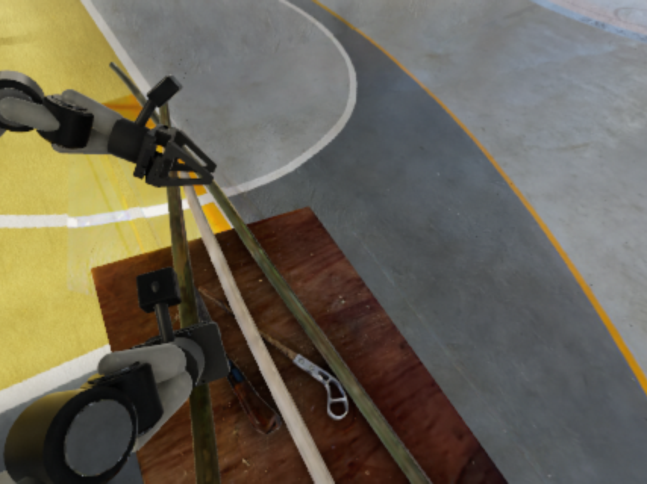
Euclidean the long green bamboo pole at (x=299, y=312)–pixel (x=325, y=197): 1.34 meters
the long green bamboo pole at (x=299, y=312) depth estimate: 0.71 meters
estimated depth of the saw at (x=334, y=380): 0.65 meters
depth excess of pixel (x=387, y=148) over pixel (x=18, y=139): 0.57 meters
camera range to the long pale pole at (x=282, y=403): 0.59 meters
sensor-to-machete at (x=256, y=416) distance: 0.57 meters
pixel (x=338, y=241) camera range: 1.81 meters
